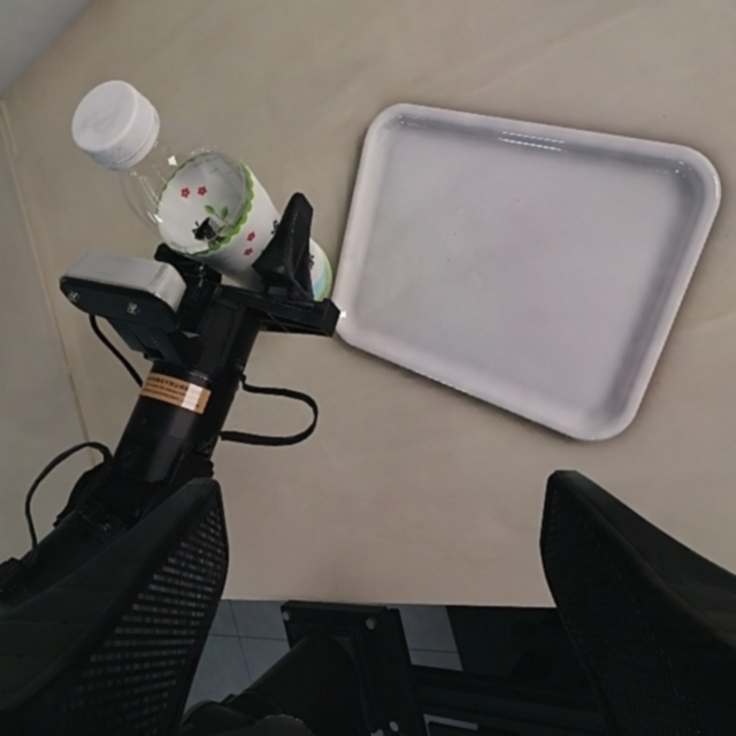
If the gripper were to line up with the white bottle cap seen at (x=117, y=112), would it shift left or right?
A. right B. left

B.

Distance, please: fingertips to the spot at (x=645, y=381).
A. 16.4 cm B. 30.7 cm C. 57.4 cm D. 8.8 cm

B.

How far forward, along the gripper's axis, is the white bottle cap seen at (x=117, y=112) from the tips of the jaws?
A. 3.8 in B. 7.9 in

B.

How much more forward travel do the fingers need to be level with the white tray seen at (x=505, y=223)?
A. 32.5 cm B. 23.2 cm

A.

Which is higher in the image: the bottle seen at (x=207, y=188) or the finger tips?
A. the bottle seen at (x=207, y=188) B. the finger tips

A.

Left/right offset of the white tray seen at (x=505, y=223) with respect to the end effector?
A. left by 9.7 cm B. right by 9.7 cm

B.

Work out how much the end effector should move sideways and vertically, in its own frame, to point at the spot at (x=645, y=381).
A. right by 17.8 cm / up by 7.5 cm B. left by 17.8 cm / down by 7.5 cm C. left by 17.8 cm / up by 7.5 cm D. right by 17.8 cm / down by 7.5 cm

D.

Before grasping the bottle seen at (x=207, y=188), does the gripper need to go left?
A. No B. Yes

B.

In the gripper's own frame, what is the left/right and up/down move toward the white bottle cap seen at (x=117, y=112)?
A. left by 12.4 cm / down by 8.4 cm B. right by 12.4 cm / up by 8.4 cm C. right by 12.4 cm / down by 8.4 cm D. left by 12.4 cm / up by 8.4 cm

D.

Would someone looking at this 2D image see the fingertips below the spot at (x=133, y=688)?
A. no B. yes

A.

